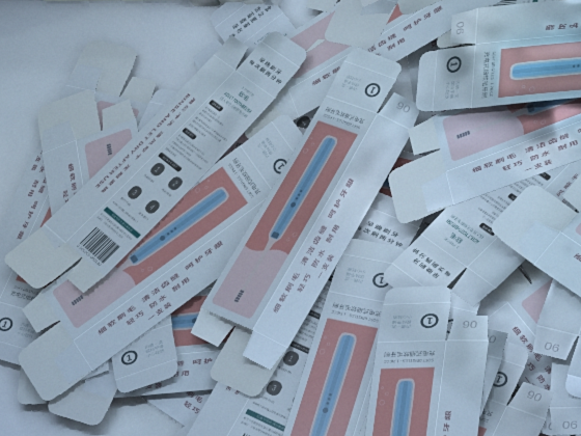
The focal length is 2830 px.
Q1. Tell me if the flat carton seen at (308, 199) is beyond 0.8 meters from the camera.
A: No B: Yes
A1. B

Q2. I want to know how far point (333, 126) is from the camera.
A: 1.0 meters B: 1.9 meters
A2. B

Q3. depth from camera for point (166, 271)
A: 1.9 meters B: 3.7 meters
A3. A

Q4. Taking 4 meters as the threshold, is point (258, 408) beyond it from the camera?
A: Yes B: No
A4. B

Q5. what depth is point (35, 324) at
A: 0.9 meters B: 4.2 meters C: 1.9 meters D: 0.4 meters
A5. C

